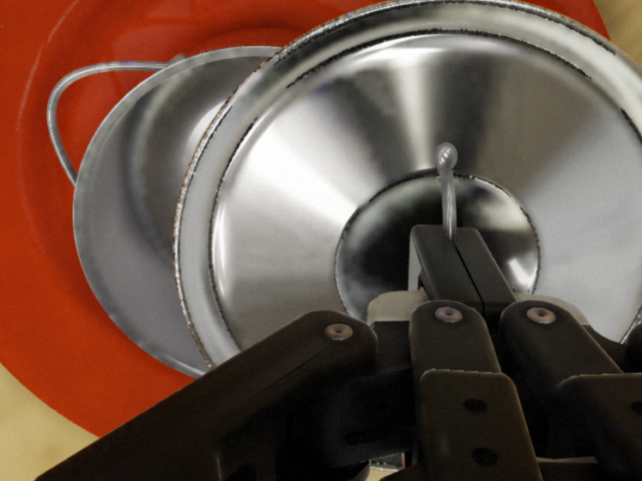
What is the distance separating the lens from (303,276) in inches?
7.01

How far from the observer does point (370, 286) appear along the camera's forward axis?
7.17 inches

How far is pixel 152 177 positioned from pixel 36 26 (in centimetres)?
7.0

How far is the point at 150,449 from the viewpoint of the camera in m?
0.095

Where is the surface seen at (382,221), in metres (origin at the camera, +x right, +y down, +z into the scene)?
(0.014, -0.004, 0.176)

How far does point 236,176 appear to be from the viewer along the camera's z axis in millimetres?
172

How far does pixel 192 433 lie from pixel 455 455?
3.2 cm

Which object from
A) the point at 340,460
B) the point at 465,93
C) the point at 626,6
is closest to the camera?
the point at 340,460

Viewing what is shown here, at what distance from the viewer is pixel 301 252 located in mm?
176

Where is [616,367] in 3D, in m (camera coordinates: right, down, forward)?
(0.042, 0.018, 0.115)

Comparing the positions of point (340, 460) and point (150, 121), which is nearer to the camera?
point (340, 460)

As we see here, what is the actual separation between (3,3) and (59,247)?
0.098 m

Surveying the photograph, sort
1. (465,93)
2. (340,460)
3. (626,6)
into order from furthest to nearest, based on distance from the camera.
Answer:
(626,6), (465,93), (340,460)

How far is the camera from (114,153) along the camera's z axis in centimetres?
27.6

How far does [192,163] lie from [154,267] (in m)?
0.140

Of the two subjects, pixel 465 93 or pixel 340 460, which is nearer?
pixel 340 460

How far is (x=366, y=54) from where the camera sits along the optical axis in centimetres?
16.2

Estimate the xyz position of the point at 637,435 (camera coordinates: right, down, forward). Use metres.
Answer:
(0.037, 0.022, 0.094)

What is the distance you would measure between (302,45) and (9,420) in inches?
10.47

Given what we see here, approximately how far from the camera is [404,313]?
138mm

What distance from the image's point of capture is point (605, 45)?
15.9 cm

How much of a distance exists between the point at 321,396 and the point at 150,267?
0.623ft

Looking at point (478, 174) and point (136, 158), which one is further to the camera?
point (136, 158)
